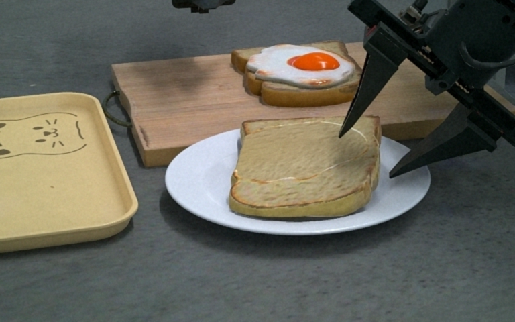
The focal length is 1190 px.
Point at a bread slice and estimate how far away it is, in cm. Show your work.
Location: (265, 170)
Edges: (236, 165), (380, 165)
Size in pixels = 380 − 236 = 144 px
True size ≈ 11.0 cm
Distance = focal length × true size / size in pixels = 1190 × 11.0 / 144 = 90.9 cm
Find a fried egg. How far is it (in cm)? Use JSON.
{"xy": [327, 73], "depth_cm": 106.9}
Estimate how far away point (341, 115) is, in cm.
103.9
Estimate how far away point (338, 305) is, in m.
0.769
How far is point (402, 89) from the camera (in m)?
1.097
